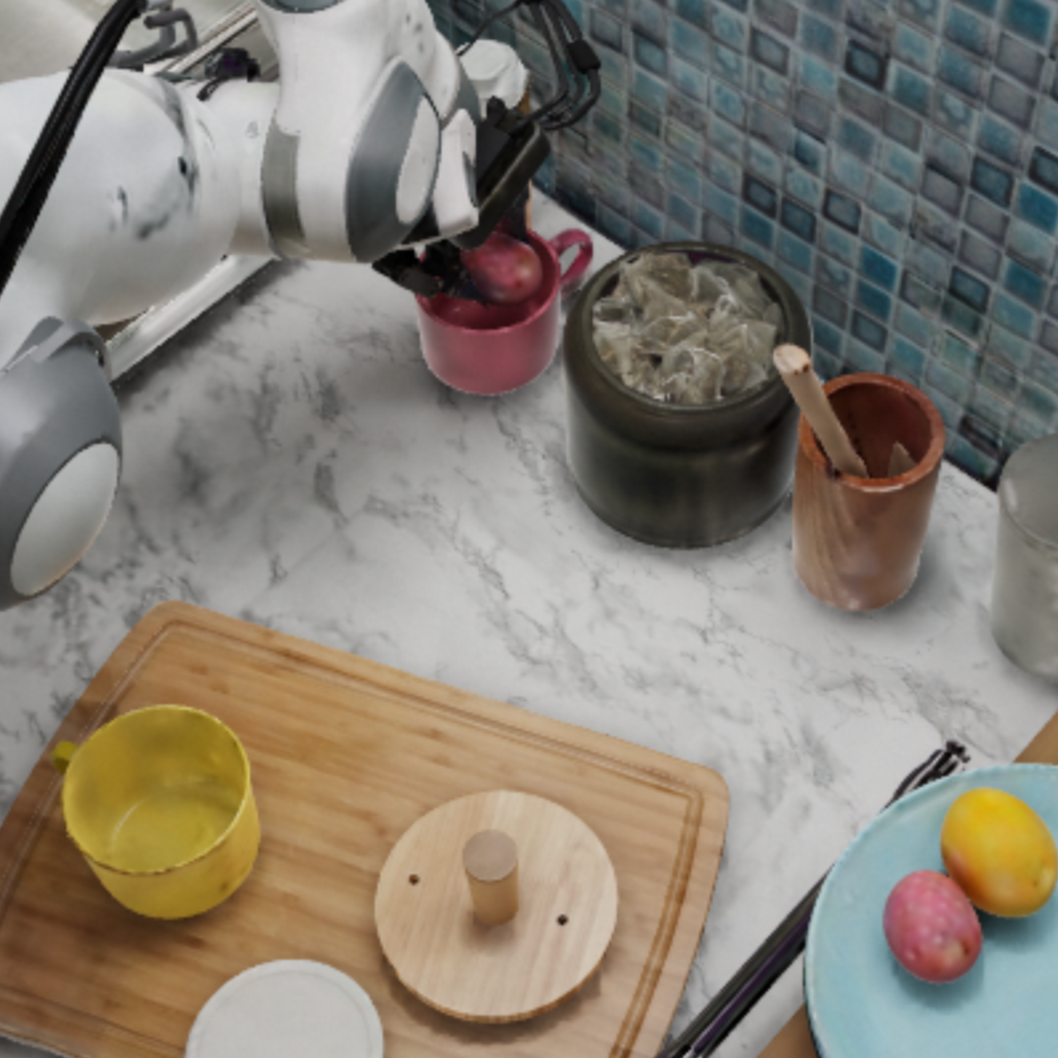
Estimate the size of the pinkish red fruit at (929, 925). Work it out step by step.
True size ≈ 5.9 cm
Endpoints: (899, 880), (962, 975)
Apparent size = √((962 − 899)² + (975 − 880)²) = 114 px
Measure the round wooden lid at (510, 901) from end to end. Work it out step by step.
True size ≈ 14.2 cm
Endpoints: (383, 944), (613, 868)
Apparent size = √((613 − 383)² + (944 − 868)²) = 242 px
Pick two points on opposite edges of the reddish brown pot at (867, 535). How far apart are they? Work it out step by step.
True size ≈ 8.8 cm
Endpoints: (794, 479), (932, 505)
Apparent size = √((932 − 794)² + (505 − 479)²) = 140 px
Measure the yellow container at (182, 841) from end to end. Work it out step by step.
True size ≈ 12.4 cm
Endpoints: (140, 709), (178, 916)
Apparent size = √((178 − 140)² + (916 − 709)²) = 210 px
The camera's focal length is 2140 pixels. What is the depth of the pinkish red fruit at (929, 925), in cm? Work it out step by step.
Distance from the camera = focal length × true size ÷ apparent size = 2140 × 5.9 ÷ 114 = 110.8 cm
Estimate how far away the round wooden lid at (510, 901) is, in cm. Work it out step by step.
Distance from the camera = focal length × true size ÷ apparent size = 2140 × 14.2 ÷ 242 = 125.6 cm
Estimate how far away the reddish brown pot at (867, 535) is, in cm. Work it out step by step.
Distance from the camera = focal length × true size ÷ apparent size = 2140 × 8.8 ÷ 140 = 134.5 cm
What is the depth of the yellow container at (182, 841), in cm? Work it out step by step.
Distance from the camera = focal length × true size ÷ apparent size = 2140 × 12.4 ÷ 210 = 126.4 cm
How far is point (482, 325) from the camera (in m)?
1.561
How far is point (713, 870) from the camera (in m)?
1.303
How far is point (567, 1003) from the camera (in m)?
1.253
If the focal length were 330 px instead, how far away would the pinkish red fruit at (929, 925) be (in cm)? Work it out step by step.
Distance from the camera = focal length × true size ÷ apparent size = 330 × 5.9 ÷ 114 = 17.1 cm
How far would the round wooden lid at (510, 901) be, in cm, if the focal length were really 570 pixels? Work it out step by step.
Distance from the camera = focal length × true size ÷ apparent size = 570 × 14.2 ÷ 242 = 33.4 cm
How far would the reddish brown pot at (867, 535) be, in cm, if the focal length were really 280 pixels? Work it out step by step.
Distance from the camera = focal length × true size ÷ apparent size = 280 × 8.8 ÷ 140 = 17.6 cm
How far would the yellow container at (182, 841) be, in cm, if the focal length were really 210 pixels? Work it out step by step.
Distance from the camera = focal length × true size ÷ apparent size = 210 × 12.4 ÷ 210 = 12.4 cm
